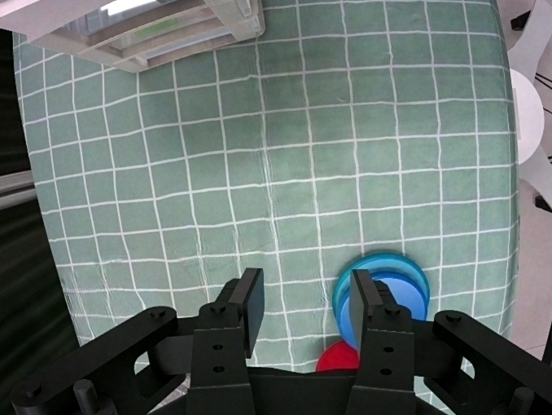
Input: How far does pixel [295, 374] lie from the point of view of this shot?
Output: 8.1 centimeters
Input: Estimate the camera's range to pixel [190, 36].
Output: 31.9 centimeters
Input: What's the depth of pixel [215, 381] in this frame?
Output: 6.9 centimeters
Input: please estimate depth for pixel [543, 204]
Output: 100.3 centimeters
